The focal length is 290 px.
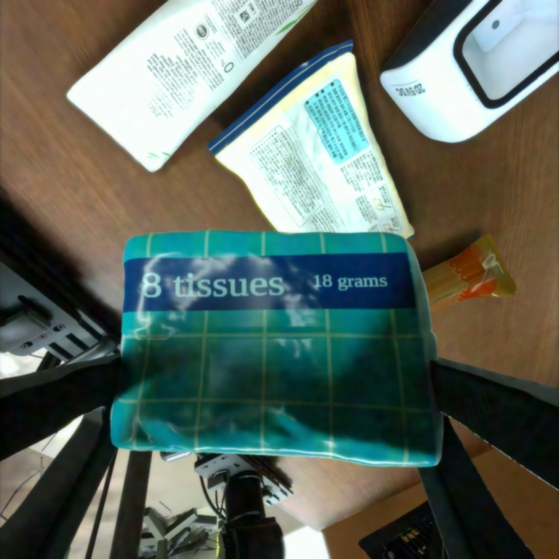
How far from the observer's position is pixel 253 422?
0.06m

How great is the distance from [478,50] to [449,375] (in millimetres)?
294

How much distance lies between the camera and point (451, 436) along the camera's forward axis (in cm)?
6.5

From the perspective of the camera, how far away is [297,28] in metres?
0.23

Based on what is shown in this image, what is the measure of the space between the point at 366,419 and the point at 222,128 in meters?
0.26

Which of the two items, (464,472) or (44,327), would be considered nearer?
(464,472)

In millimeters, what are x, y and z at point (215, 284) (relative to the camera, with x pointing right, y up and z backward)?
(-16, -1, -73)

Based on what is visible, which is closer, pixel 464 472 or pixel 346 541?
pixel 464 472

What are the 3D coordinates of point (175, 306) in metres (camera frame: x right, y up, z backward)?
(-0.026, -0.007, -0.074)

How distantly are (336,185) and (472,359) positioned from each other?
1.576 ft

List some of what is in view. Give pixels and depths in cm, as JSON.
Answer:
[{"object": "white tube", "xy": [217, 56], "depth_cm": 19.5}, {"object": "small tissue pack", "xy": [332, 324], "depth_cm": 6.7}]

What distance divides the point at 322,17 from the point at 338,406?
286 millimetres

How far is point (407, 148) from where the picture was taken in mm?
301

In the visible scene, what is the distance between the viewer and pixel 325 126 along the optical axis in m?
0.24

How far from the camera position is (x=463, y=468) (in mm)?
60

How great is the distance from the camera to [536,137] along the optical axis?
1.085 ft

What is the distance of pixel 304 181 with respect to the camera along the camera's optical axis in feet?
0.86

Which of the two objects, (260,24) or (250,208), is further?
(250,208)
